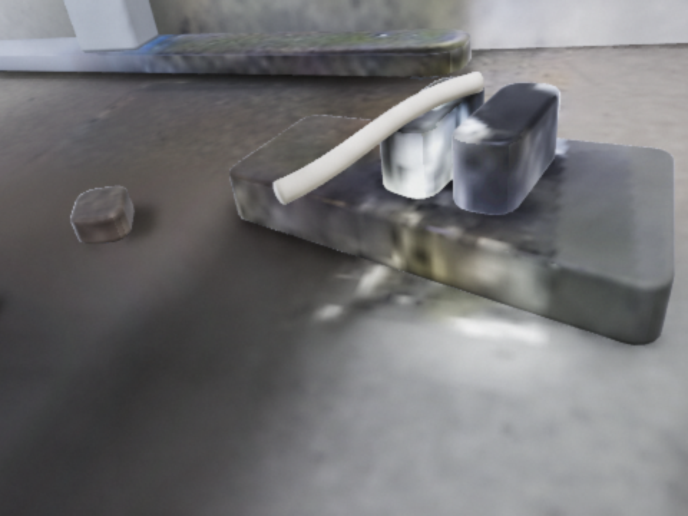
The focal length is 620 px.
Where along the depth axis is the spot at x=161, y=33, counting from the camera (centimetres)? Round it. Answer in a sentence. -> The distance from the camera to the spot at x=161, y=33 is 72 centimetres.
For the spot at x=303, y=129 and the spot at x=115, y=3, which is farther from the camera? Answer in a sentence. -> For the spot at x=303, y=129 versus the spot at x=115, y=3, the deeper object is the spot at x=115, y=3.
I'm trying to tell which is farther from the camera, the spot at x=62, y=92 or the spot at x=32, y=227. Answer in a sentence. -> Between the spot at x=62, y=92 and the spot at x=32, y=227, the more distant from the lens is the spot at x=62, y=92.
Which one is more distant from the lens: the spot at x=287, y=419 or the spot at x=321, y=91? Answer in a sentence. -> Of the spot at x=287, y=419 and the spot at x=321, y=91, the camera is farther from the spot at x=321, y=91.
